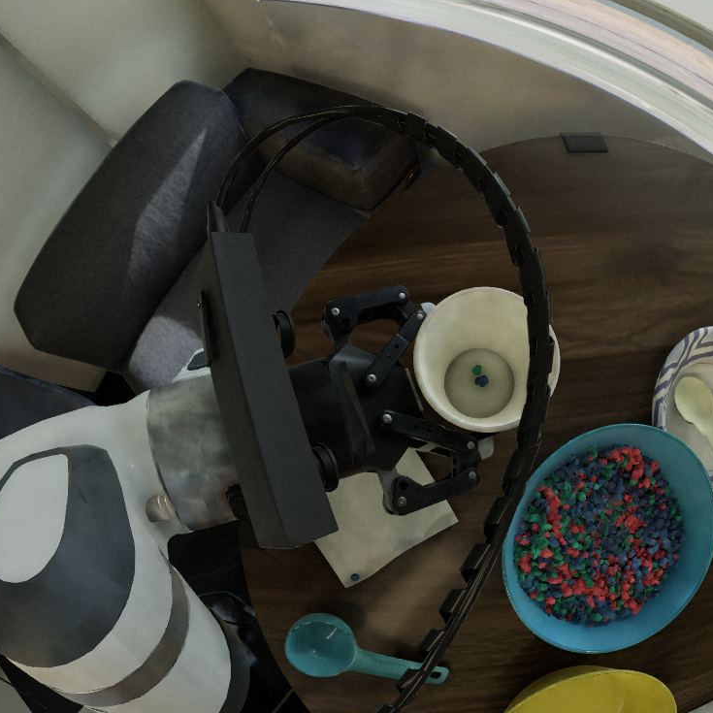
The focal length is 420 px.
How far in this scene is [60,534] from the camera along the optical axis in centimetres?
11.8

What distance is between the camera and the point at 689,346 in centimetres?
27.2

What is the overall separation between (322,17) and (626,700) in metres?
1.450

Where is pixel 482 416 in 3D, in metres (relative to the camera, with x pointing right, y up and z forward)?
(0.104, -0.050, 0.334)

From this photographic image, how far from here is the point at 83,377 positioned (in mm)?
1650

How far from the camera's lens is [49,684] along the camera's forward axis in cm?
9.9

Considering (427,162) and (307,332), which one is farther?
(427,162)

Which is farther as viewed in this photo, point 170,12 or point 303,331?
point 170,12

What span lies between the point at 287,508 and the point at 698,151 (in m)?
0.904

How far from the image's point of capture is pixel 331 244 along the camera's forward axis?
116.4cm

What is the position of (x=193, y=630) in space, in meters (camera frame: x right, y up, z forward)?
(-0.077, -0.126, 0.156)

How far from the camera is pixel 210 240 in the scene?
17.0cm

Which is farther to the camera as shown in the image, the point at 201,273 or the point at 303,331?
the point at 303,331

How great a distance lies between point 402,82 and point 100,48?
3.170 ft

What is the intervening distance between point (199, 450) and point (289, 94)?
1173mm

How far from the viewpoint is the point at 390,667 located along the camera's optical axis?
0.291m

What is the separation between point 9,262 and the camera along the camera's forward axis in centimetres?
106.9
